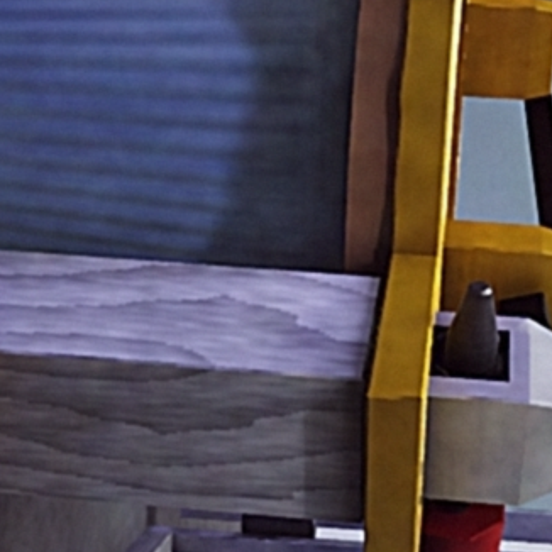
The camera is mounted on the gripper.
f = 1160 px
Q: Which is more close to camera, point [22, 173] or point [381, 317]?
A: Point [381, 317] is nearer the lens.
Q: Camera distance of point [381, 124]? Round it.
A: That's 0.14 meters.
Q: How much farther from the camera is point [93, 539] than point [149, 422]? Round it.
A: That's about 0.29 meters.
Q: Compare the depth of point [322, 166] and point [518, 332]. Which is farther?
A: I think point [322, 166].
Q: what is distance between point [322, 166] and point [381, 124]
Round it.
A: 0.02 meters or so.
